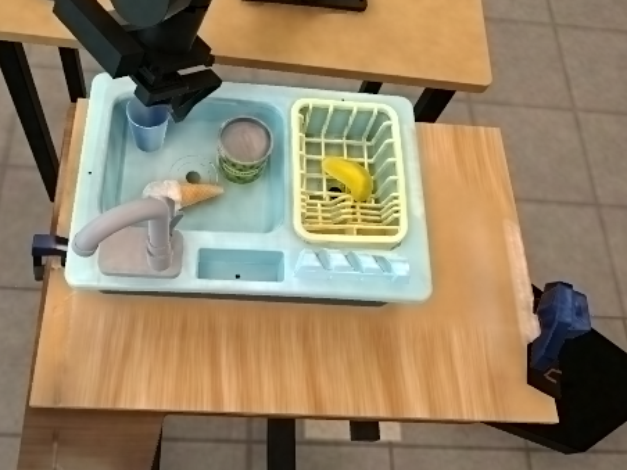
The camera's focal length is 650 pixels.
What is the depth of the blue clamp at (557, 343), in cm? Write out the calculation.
Real span ≈ 13.3 cm
Edges: (551, 396), (565, 282)
Span in the image = √((565 − 551)² + (396 − 282)²) = 115 px
Depth = focal length × real span / span in the image = 650 × 13.3 / 115 = 75.2 cm
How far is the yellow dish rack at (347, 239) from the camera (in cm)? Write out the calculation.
Real span ≈ 13.3 cm
Edges: (291, 174), (403, 174)
Span in the image = 403 − 291 = 112 px
Depth = focal length × real span / span in the image = 650 × 13.3 / 112 = 77.2 cm
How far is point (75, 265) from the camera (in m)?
0.674
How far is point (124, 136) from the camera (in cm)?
80.7
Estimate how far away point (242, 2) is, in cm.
100.2
